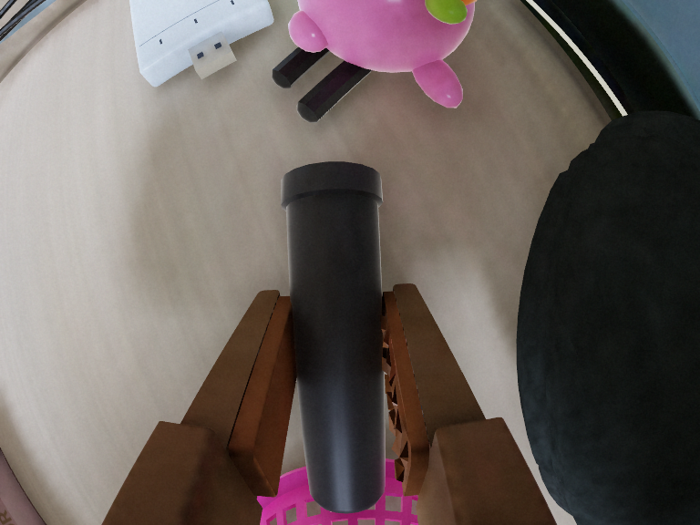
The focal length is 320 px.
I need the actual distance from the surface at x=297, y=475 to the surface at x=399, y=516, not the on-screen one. Going straight from the surface at x=297, y=475 to the surface at x=399, y=516 covers 1 inch.
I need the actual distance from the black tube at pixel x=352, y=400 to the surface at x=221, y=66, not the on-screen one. Going straight from the black tube at pixel x=352, y=400 to the surface at x=221, y=66 covers 4 inches.
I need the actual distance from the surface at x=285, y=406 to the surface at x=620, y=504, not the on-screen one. Going straight from the surface at x=285, y=406 to the surface at x=620, y=504 covers 2 inches.
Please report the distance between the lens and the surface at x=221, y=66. The depth of the surface at x=221, y=66 is 3 inches.
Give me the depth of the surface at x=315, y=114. The surface at x=315, y=114 appears at a camera distance of 3 inches.
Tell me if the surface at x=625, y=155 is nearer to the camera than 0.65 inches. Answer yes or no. no
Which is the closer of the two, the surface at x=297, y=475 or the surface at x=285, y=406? Of the surface at x=297, y=475 and the surface at x=285, y=406, the one in front from the camera's view is the surface at x=285, y=406.
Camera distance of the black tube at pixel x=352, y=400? The z-distance from the camera to the black tube at pixel x=352, y=400 is 2 inches.
